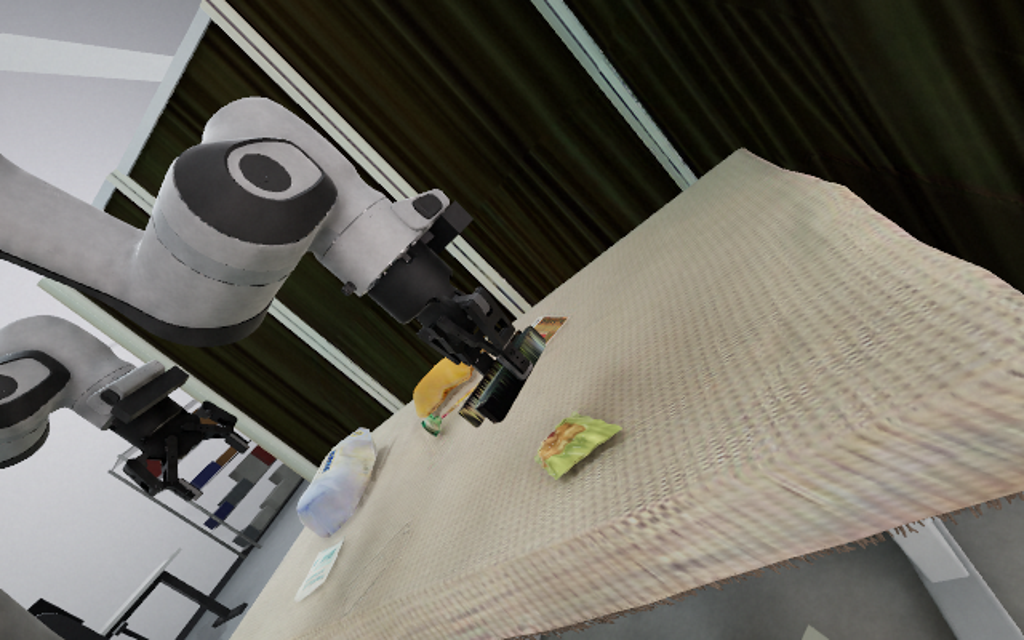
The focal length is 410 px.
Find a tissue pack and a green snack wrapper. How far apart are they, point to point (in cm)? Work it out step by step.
Tissue pack: pixel (332, 482), depth ≈ 82.2 cm
Green snack wrapper: pixel (570, 447), depth ≈ 39.4 cm
Gap across the image ≈ 46.0 cm
Depth gap = 82.2 - 39.4 = 42.8 cm
Distance = √(gap across the image² + depth gap²) = √(46.0² + 42.8²) = 62.8 cm
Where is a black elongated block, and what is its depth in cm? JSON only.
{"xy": [493, 392], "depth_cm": 40.6}
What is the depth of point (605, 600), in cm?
34.3
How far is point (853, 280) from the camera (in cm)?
31.4
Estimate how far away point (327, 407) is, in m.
1.463
